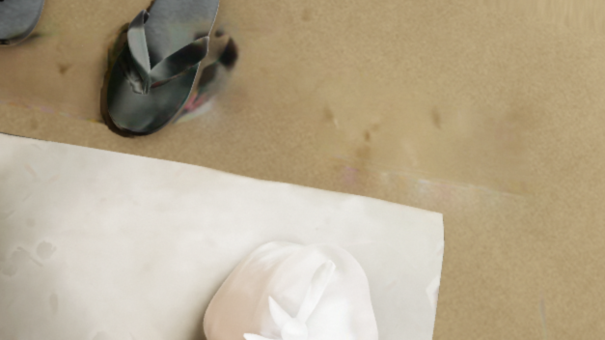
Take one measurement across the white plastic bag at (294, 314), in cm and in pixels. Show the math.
Real size ≈ 17.7 cm
Edges: (204, 333), (370, 299)
Apparent size = √((370 − 204)² + (333 − 299)²) = 169 px
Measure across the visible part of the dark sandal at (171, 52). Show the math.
Real size ≈ 10.3 cm
Edges: (127, 33), (199, 64)
Apparent size = √((199 − 127)² + (64 − 33)²) = 78 px
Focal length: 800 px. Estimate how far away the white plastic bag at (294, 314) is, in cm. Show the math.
Distance = focal length × real size / apparent size = 800 × 17.7 / 169 = 83.8 cm
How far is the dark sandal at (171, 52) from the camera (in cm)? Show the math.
Distance = focal length × real size / apparent size = 800 × 10.3 / 78 = 105.6 cm
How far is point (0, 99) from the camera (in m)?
1.066
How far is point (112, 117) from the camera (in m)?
1.072
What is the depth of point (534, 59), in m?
1.249
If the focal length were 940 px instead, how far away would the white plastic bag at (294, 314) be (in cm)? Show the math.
Distance = focal length × real size / apparent size = 940 × 17.7 / 169 = 98.4 cm
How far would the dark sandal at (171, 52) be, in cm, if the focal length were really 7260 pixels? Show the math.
Distance = focal length × real size / apparent size = 7260 × 10.3 / 78 = 958.7 cm
